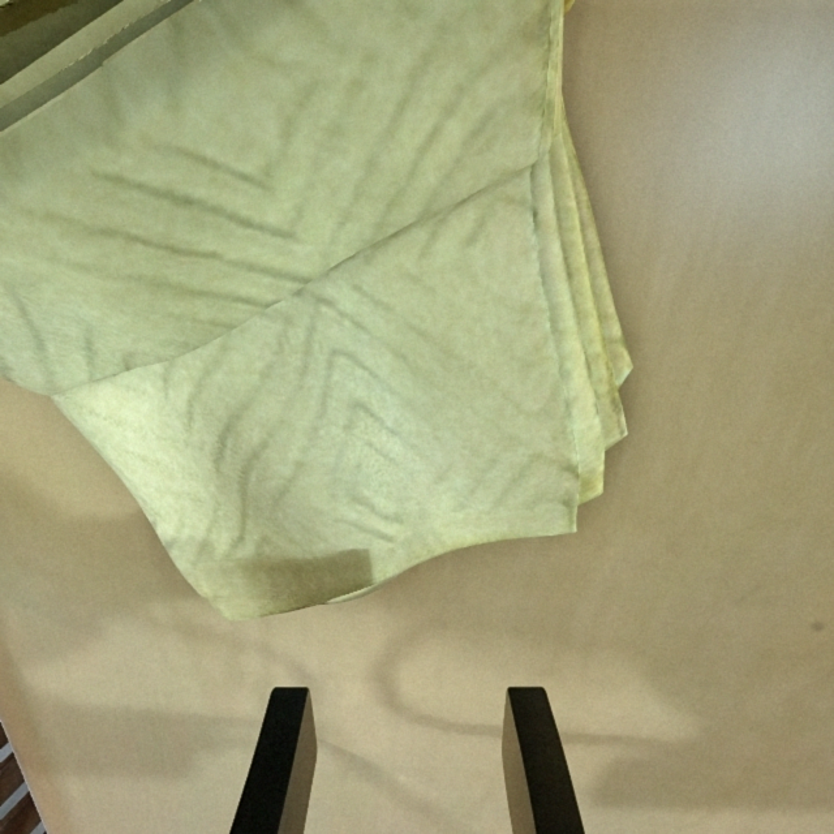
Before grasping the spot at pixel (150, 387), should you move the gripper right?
no
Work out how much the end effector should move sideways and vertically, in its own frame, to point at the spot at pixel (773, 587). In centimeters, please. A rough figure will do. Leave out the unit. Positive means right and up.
(15, -5)
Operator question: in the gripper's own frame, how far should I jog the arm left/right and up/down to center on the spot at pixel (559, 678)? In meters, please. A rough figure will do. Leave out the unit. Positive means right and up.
(0.07, -0.10)
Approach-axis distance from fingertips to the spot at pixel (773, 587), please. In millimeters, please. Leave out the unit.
88
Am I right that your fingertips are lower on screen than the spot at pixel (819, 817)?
no
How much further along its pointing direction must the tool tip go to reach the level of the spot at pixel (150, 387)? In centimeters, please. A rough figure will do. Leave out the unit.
6
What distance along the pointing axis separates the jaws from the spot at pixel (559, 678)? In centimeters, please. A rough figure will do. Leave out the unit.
9
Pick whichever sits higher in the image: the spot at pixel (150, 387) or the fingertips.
the spot at pixel (150, 387)
